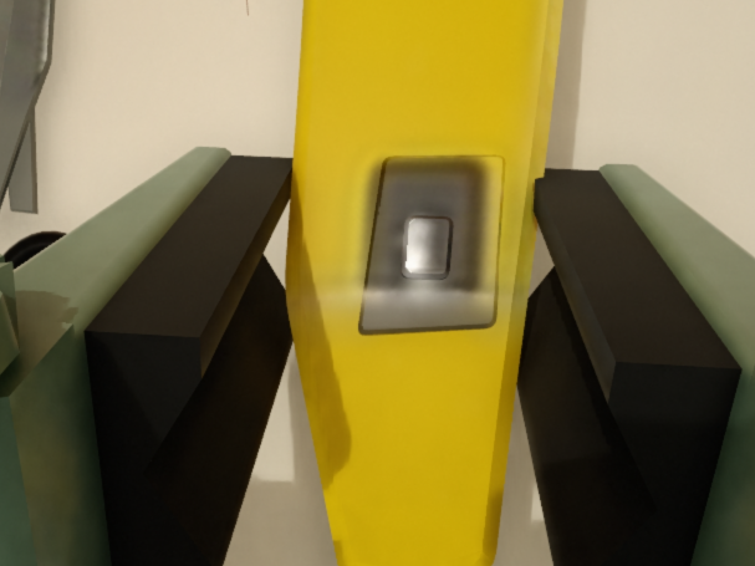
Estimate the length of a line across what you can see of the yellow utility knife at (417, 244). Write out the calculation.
Physical span ≈ 2.6 cm
Endpoints: (287, 236), (533, 252)
Span in pixels = sqrt((533 - 287)^2 + (252 - 236)^2) = 247 px
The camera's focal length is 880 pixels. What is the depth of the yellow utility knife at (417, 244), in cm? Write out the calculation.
Distance from the camera = focal length * physical span / span in pixels = 880 * 2.6 / 247 = 9.3 cm
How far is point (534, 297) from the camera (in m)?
0.103
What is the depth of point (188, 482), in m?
0.066
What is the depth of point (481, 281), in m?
0.092
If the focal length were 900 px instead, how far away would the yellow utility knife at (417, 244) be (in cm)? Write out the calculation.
Distance from the camera = focal length * physical span / span in pixels = 900 * 2.6 / 247 = 9.5 cm
